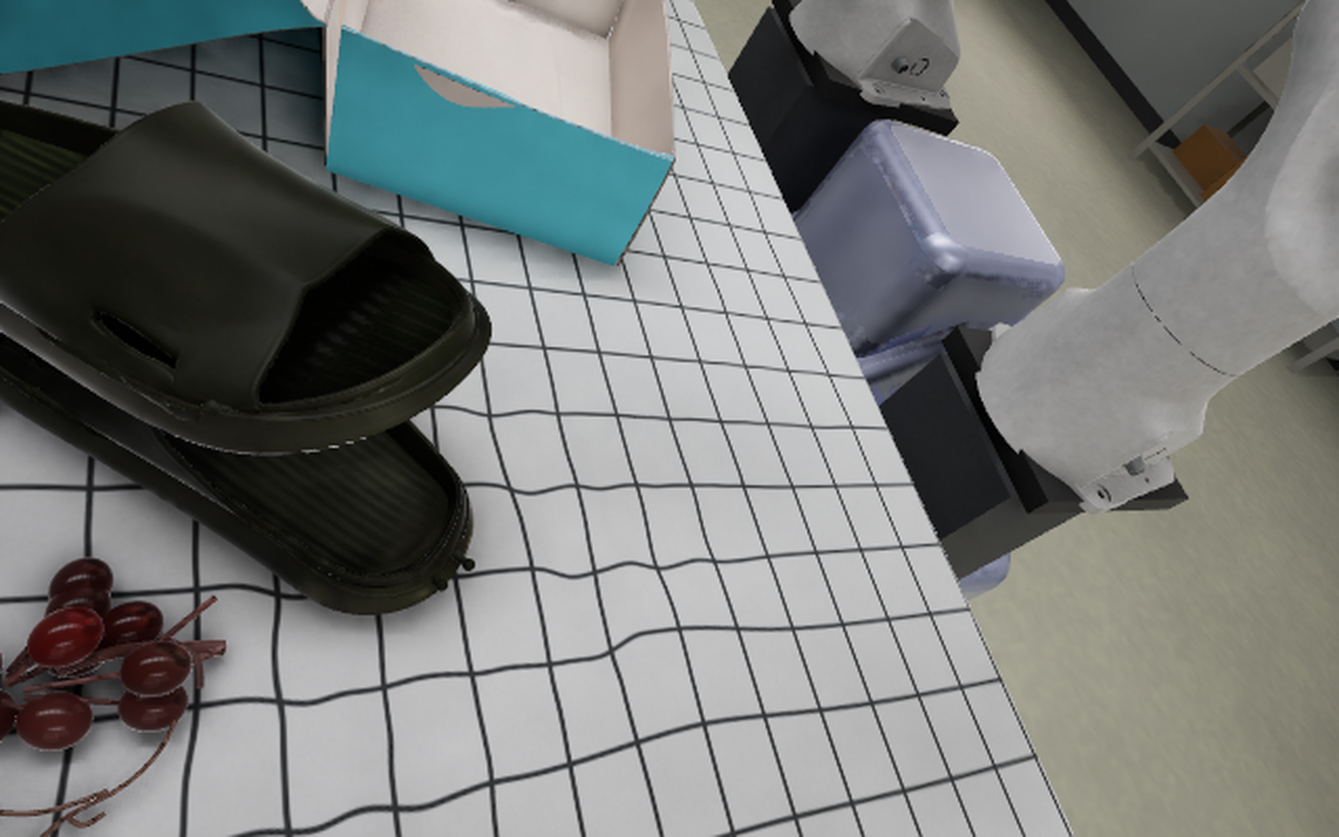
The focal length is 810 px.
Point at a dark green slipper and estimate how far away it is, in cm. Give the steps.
Location: (134, 241)
Edge pixels: (129, 412), (282, 163)
Span in pixels = √((282 − 129)² + (412 − 163)²) = 292 px
Actual span ≈ 10.7 cm
Distance = focal length × actual span ÷ span in pixels = 810 × 10.7 ÷ 292 = 29.7 cm
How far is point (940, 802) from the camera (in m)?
0.451
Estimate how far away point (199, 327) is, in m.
0.285
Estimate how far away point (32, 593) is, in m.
0.311
